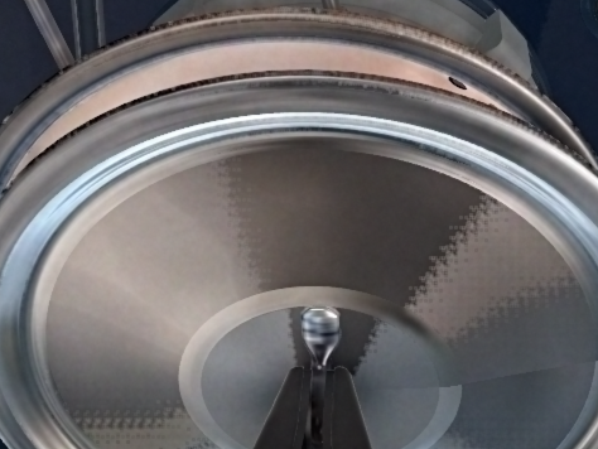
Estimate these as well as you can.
Is the camera more than 20 cm away from the surface at (467, 107)? True or false? -> false
Has the surface at (501, 95) got more than 7 cm of space between it and the camera? True or false? -> true
what depth is the surface at (389, 151) at
Report lengths in cm. Roughly is fine. Just the number. -> 12
Quick one: depth of the surface at (146, 209)? Report lengths in cm. Roughly is fine. Just the number. -> 13
The surface at (488, 428): less than 8 cm from camera? True or false? -> false
